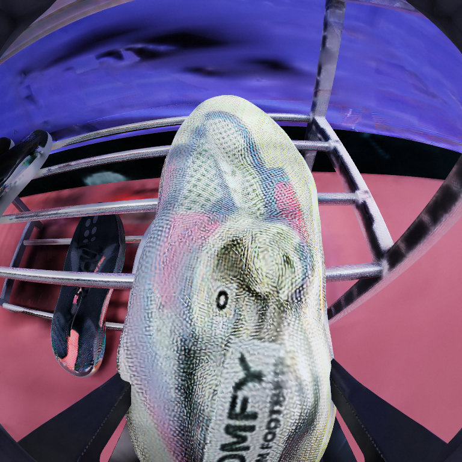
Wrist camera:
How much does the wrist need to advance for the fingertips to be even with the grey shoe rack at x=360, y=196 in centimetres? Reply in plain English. The approach depth from the fingertips to the grey shoe rack at x=360, y=196 is about 11 centimeters.
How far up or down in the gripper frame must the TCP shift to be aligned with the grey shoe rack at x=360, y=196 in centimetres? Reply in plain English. In the wrist view, the vertical jog that puts the tool tip in line with the grey shoe rack at x=360, y=196 is 4 centimeters up.
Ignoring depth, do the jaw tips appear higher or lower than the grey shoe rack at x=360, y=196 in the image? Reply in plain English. In the image, the jaw tips appear lower than the grey shoe rack at x=360, y=196.
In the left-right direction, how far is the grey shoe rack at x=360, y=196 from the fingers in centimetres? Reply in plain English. The arm's lateral step to align the jaws with the grey shoe rack at x=360, y=196 is 10 centimeters right.
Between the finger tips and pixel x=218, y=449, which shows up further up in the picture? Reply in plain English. The finger tips are further up in the picture.
